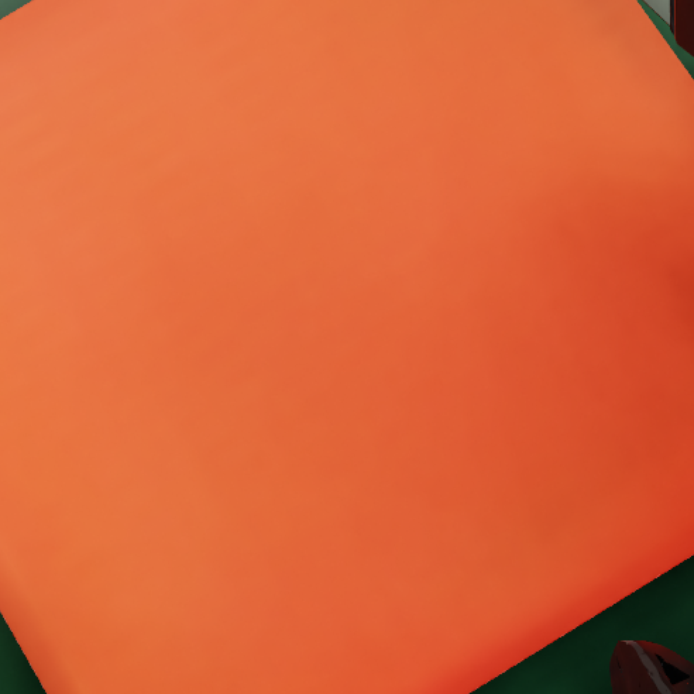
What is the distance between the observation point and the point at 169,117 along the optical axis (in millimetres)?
134

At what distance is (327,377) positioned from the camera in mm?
129

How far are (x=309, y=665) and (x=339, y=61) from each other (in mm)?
94

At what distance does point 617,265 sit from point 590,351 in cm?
1.4

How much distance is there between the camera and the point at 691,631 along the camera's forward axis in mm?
141

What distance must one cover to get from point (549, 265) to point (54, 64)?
8.5 cm

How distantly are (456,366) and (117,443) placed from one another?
0.053 metres

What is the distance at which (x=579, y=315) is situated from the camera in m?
0.134

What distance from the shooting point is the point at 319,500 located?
0.126 metres

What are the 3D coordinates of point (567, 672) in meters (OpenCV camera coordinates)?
(0.036, 0.053, 0.138)

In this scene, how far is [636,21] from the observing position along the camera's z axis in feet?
0.468

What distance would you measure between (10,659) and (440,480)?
0.248ft

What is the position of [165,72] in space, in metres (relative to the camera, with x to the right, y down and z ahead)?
(-0.029, -0.044, 0.135)

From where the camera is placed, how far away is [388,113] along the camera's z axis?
0.137 meters

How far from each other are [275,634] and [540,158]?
0.084m

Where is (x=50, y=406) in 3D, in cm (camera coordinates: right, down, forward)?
(-4.6, 0.9, 12.5)

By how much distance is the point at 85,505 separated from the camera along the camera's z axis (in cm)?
12.3

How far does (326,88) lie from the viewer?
0.137 metres
